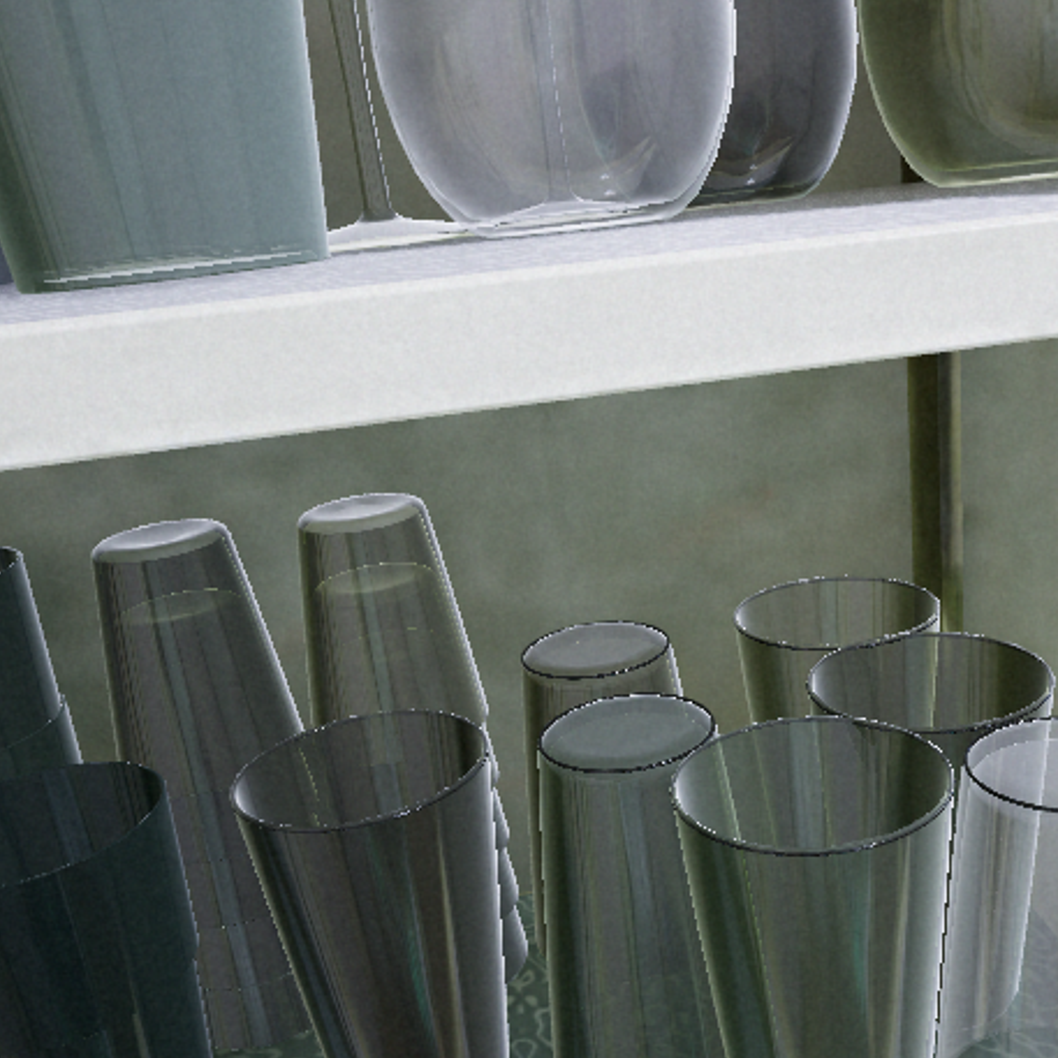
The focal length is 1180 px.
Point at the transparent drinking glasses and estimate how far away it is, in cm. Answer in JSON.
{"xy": [862, 934], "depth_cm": 34.0}
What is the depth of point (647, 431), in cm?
51.4
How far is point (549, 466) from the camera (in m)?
0.511
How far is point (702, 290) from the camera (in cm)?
19.1
